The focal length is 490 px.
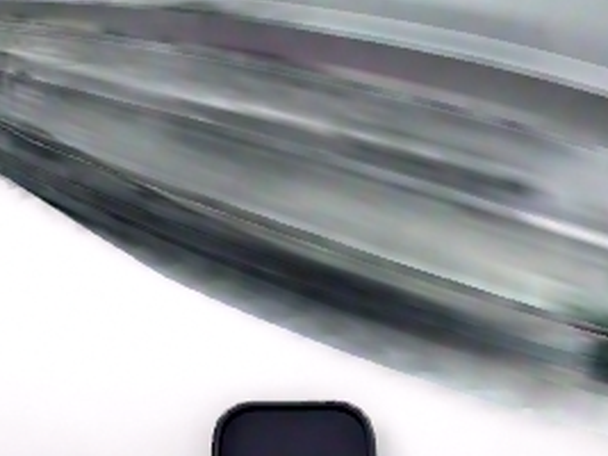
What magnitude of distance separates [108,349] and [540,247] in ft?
0.416

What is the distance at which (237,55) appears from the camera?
4.13 inches

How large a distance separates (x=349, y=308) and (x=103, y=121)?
92 mm

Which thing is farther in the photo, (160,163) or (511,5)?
(160,163)

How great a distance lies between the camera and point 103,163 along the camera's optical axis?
14.6cm

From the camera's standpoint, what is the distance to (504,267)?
89 mm

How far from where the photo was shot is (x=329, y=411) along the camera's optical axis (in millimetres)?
121

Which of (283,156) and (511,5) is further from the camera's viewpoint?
(283,156)

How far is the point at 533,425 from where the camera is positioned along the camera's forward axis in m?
0.122

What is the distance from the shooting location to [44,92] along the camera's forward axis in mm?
133

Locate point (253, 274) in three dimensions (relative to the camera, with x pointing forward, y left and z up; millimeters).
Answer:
(161, 17, -16)

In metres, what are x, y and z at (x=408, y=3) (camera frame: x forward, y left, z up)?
(0.078, -0.019, 0.039)

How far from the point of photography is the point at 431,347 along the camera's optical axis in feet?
0.465

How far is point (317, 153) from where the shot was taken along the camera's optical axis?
0.100 m

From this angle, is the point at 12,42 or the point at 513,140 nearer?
the point at 513,140

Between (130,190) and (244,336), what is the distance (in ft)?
0.197

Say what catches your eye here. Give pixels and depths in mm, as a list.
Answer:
- tray (342, 185): 99 mm

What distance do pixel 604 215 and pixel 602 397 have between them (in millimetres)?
78
